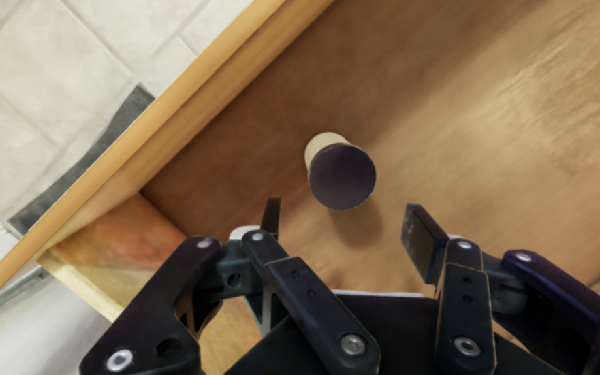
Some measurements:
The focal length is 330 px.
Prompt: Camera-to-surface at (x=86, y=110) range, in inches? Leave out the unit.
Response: 35.0

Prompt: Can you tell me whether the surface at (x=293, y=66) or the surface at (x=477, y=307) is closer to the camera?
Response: surface at (x=477, y=307)

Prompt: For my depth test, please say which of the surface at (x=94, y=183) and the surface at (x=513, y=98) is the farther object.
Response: surface at (x=513, y=98)

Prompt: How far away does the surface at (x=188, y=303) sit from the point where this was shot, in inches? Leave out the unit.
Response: 3.7

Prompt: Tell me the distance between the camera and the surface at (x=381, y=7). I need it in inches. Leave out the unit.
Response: 10.6

